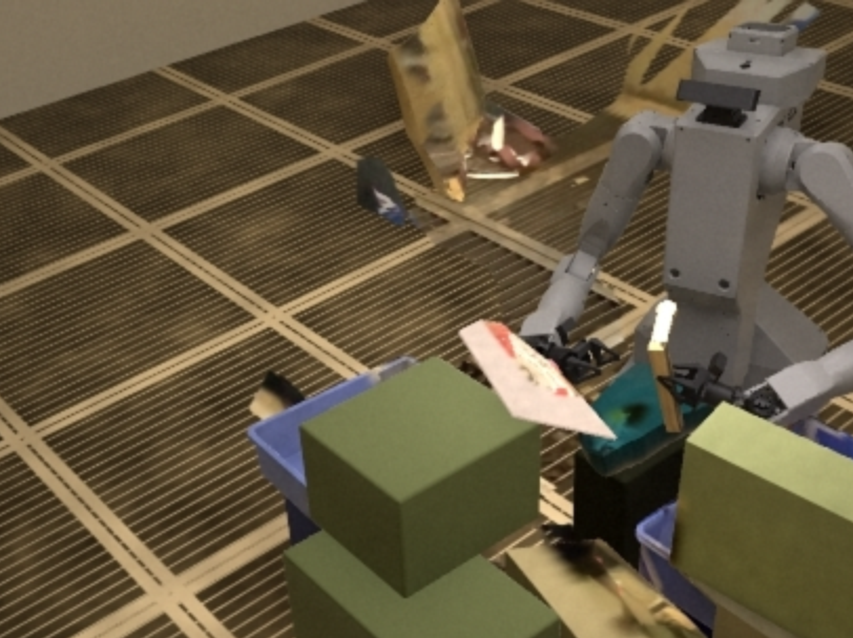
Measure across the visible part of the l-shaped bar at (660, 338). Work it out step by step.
Real size ≈ 16.0 cm
Edges: (660, 375), (662, 302)
Size in pixels = √((662 − 660)² + (375 − 302)²) = 73 px
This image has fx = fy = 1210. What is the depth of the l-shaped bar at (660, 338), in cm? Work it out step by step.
Distance = focal length × real size / size in pixels = 1210 × 16.0 / 73 = 265.2 cm
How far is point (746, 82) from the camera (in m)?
2.722
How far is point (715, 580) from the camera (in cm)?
231.2
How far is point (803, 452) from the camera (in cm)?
211.7
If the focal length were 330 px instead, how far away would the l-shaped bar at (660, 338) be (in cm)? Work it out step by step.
Distance = focal length × real size / size in pixels = 330 × 16.0 / 73 = 72.3 cm
